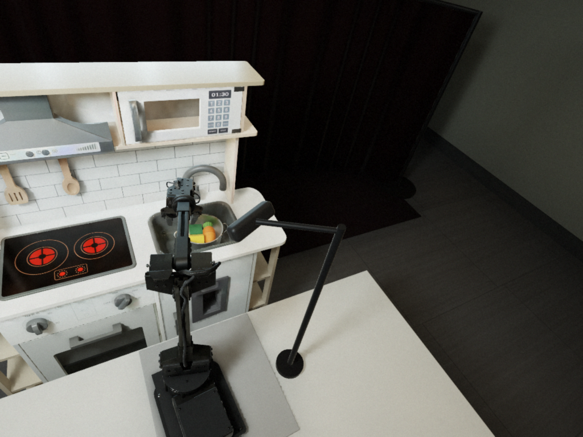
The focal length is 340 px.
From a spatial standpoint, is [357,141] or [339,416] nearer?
[339,416]

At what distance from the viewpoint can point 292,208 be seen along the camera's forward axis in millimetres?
1950

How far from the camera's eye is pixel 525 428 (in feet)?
4.222

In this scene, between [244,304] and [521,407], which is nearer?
[244,304]

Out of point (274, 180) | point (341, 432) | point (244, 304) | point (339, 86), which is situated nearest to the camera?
point (341, 432)

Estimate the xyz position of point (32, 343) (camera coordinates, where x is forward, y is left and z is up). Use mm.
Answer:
(824, 619, -300)

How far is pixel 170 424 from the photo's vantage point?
2.349 ft

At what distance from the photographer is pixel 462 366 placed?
1.428 metres

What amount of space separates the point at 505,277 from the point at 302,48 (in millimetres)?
1600

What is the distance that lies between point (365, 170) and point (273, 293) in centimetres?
119.2

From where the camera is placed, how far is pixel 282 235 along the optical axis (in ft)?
3.349

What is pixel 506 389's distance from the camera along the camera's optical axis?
138.7 centimetres

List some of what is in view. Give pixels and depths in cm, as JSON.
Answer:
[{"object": "tap spout", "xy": [193, 169], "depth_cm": 96.2}, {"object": "wooden slotted spatula", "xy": [15, 189], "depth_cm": 79.9}, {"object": "wooden spoon", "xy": [72, 188], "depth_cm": 86.8}, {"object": "microwave door", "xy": [185, 119], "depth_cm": 80.7}]

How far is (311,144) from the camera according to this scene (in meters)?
2.147

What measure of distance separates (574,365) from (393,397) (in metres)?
1.219

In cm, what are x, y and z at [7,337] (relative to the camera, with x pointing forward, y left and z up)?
(77.3, 63.7, -26.8)

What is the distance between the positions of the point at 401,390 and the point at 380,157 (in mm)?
1610

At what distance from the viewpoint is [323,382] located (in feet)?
2.796
